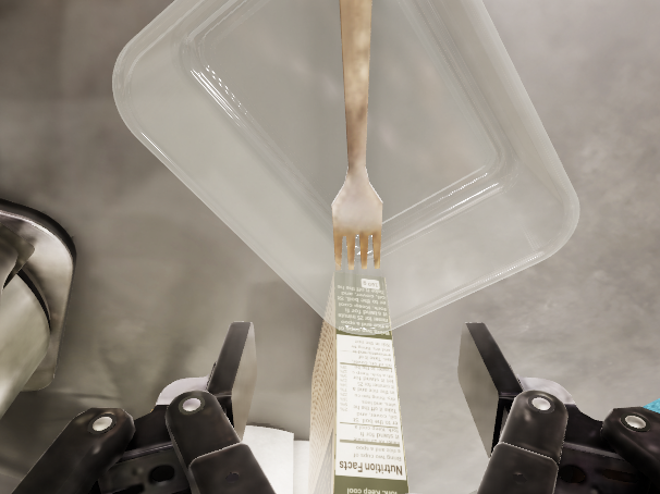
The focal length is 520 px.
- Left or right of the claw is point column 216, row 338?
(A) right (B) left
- (B)
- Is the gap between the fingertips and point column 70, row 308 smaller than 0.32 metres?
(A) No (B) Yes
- (B)
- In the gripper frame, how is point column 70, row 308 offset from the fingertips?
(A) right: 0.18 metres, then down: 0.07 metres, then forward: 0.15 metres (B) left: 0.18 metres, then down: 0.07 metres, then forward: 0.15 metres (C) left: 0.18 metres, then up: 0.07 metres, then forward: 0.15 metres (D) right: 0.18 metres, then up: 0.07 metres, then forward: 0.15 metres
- (B)
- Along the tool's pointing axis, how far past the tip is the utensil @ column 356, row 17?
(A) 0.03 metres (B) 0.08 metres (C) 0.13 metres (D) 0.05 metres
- (B)
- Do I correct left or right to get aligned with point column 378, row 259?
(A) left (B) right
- (B)
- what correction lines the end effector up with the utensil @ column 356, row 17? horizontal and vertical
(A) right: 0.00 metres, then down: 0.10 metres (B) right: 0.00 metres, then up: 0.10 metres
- (B)
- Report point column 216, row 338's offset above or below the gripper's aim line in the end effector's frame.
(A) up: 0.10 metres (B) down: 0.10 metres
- (B)
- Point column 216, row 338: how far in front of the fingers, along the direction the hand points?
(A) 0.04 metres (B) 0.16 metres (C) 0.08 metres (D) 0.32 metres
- (B)
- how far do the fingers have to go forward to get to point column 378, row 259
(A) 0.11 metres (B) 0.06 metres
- (A)
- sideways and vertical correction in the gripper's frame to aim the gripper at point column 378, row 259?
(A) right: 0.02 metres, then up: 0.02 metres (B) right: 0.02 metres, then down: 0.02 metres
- (B)
